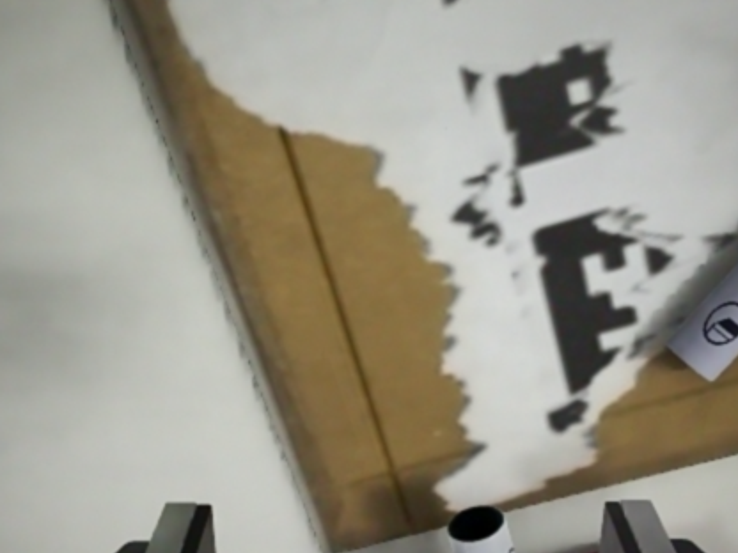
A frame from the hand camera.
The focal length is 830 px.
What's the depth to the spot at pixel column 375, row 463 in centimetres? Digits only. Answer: 25.7
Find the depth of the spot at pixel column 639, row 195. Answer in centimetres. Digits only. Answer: 23.2
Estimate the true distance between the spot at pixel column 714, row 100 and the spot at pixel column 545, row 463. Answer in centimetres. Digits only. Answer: 11.8
